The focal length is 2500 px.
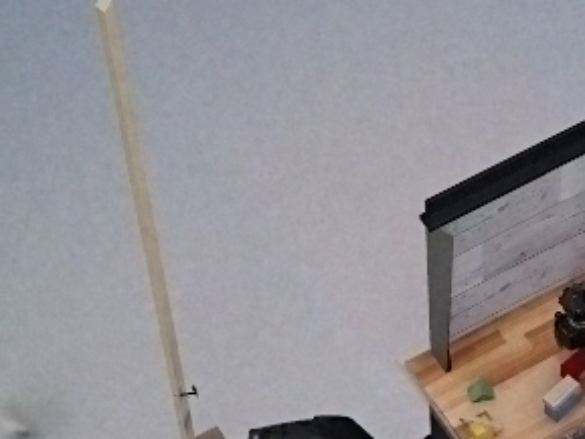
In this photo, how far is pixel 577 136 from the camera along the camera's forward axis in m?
3.74

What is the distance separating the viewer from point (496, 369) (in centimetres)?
394.8

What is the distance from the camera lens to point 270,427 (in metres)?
3.90

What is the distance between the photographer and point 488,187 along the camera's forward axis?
3707 mm

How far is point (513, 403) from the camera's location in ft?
12.82

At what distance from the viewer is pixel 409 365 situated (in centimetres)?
396.3
